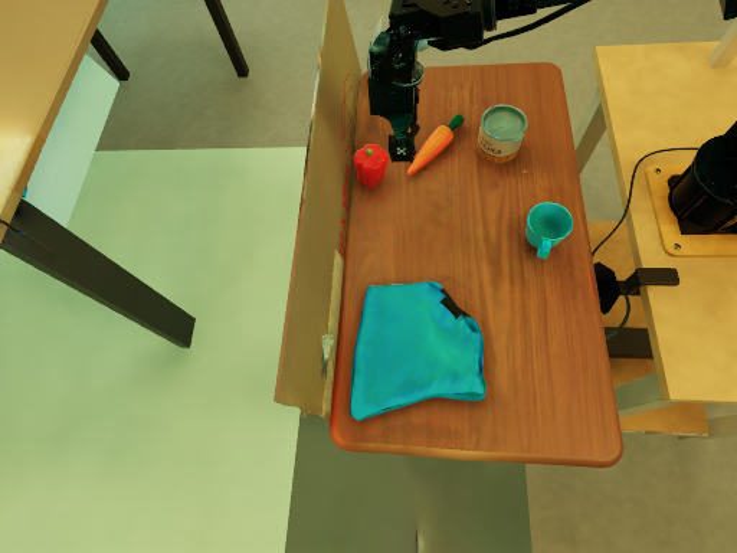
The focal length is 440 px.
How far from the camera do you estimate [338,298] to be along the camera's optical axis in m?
0.594

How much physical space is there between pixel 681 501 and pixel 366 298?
1033 mm

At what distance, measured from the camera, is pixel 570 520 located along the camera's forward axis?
105.7cm

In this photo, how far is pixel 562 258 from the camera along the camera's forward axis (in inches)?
22.90

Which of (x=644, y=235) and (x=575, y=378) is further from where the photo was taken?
(x=644, y=235)

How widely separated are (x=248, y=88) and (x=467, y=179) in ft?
4.584

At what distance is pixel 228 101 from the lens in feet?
5.646

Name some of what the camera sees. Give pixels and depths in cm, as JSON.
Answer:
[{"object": "blue folded cloth", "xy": [415, 327], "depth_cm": 54.4}, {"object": "red bell pepper", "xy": [369, 169], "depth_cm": 60.7}, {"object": "can", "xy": [503, 150], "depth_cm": 62.1}, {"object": "orange carrot", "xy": [428, 153], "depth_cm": 64.7}]

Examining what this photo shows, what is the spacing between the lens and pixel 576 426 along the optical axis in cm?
49.8

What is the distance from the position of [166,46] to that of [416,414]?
201.6 cm

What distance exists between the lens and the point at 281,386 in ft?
1.294

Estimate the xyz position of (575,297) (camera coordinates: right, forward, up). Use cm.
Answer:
(26.5, 55.9, -2.7)

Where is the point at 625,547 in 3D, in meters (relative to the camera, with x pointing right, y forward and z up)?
(0.604, 1.025, -0.637)

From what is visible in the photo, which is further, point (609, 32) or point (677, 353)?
point (609, 32)

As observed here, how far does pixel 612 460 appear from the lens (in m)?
0.482

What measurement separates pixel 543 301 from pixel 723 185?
24.0 centimetres

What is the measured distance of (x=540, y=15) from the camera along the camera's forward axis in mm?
1750

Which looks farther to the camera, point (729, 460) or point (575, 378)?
point (729, 460)
